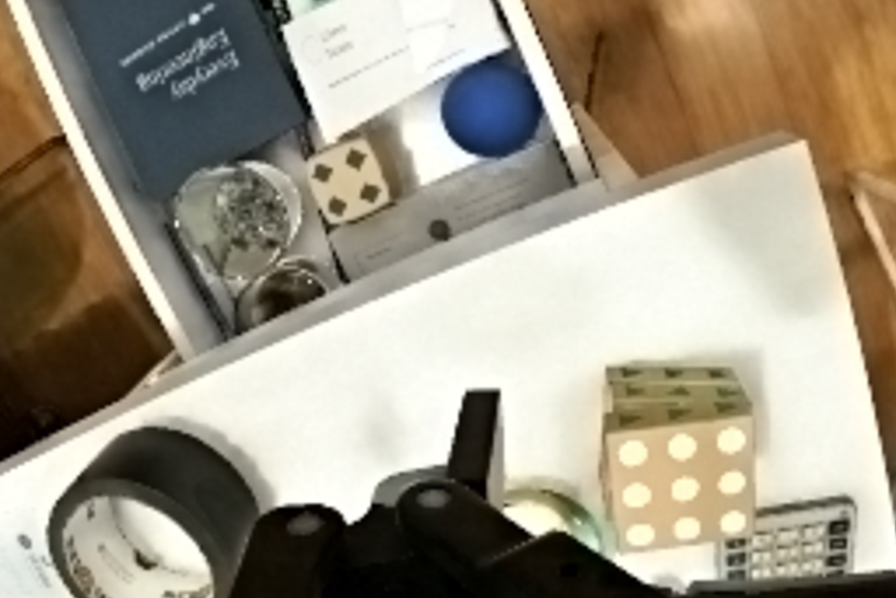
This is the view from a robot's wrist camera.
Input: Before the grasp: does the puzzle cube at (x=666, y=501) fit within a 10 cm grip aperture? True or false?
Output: True
